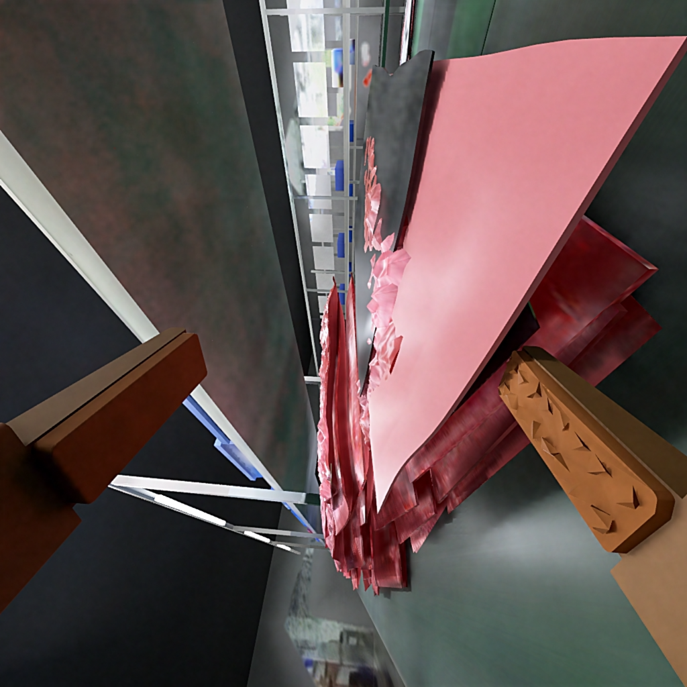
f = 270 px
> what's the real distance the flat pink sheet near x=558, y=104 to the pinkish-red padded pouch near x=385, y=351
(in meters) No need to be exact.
0.11 meters
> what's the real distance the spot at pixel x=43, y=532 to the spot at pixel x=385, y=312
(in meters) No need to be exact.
0.13 meters
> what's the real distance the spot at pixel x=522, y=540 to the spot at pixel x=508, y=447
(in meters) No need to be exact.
0.04 meters
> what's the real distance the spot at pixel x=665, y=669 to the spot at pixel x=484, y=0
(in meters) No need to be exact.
0.35 meters
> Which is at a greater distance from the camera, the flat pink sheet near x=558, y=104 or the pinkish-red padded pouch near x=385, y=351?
The pinkish-red padded pouch
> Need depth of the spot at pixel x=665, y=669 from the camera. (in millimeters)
64 millimeters
